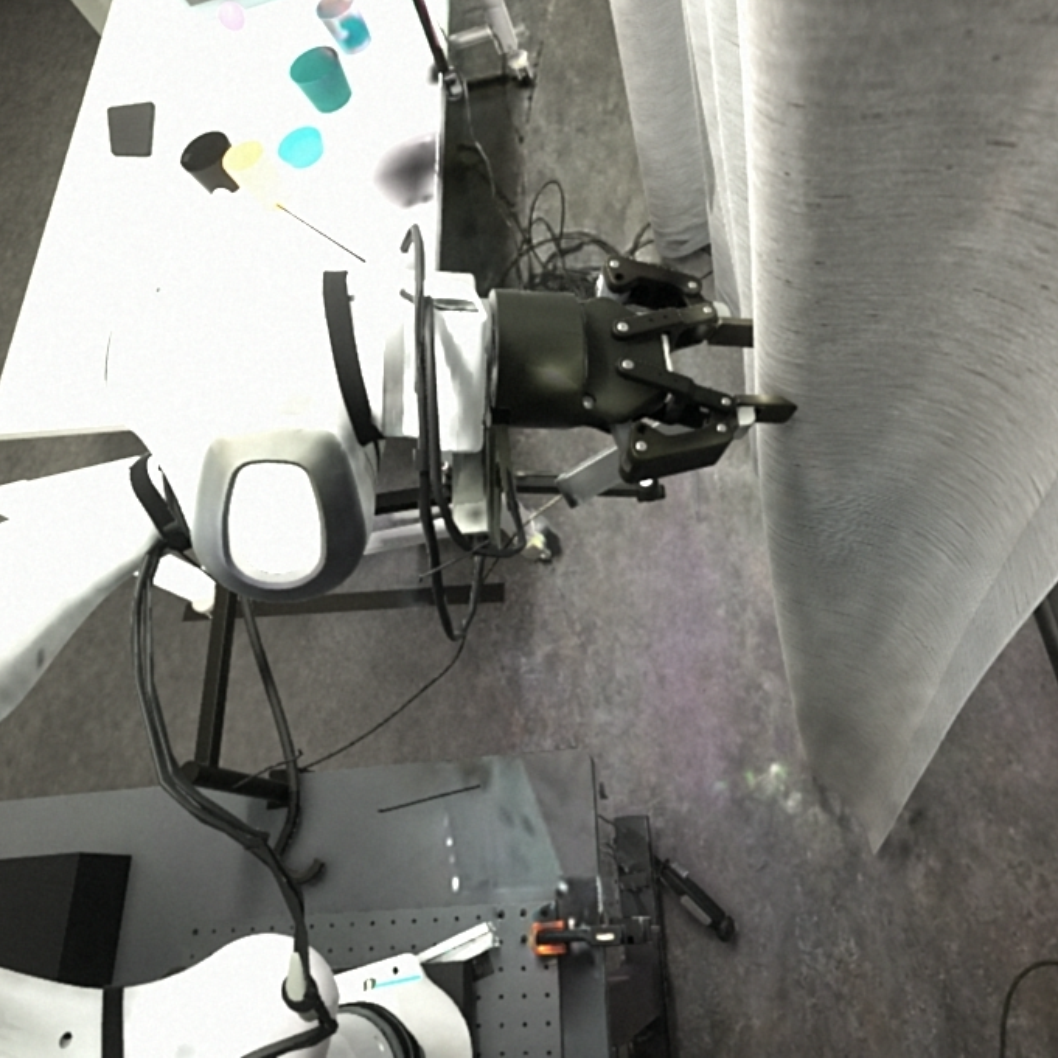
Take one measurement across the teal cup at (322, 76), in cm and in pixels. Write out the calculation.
Real span ≈ 14.2 cm
Edges: (303, 52), (345, 105)
Span in pixels = √((345 − 303)² + (105 − 52)²) = 68 px
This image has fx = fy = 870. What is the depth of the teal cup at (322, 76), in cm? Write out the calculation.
Depth = focal length × real span ÷ span in pixels = 870 × 14.2 ÷ 68 = 181.7 cm
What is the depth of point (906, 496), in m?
0.538
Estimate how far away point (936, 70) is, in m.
0.284
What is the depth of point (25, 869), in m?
1.038
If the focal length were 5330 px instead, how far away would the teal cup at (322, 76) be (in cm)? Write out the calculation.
Depth = focal length × real span ÷ span in pixels = 5330 × 14.2 ÷ 68 = 1113.0 cm
